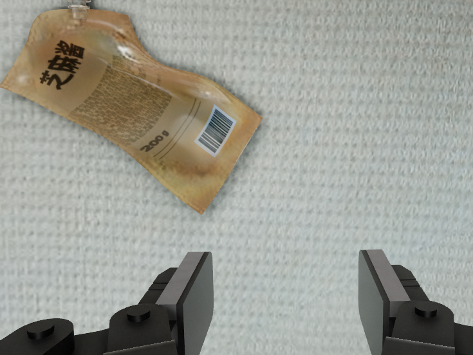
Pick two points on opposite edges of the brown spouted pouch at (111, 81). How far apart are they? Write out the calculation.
True span ≈ 18.6 cm
Opposite edges: (30, 30), (237, 161)
Span in pixels = sqrt((237 - 30)^2 + (161 - 30)^2) = 245 px
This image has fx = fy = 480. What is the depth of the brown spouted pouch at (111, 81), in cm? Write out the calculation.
Distance from the camera = focal length * true span / span in pixels = 480 * 18.6 / 245 = 36.4 cm
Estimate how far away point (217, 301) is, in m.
0.402
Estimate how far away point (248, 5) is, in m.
0.365
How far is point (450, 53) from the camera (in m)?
0.368
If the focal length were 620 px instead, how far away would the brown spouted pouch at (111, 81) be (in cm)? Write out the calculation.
Distance from the camera = focal length * true span / span in pixels = 620 * 18.6 / 245 = 47.1 cm
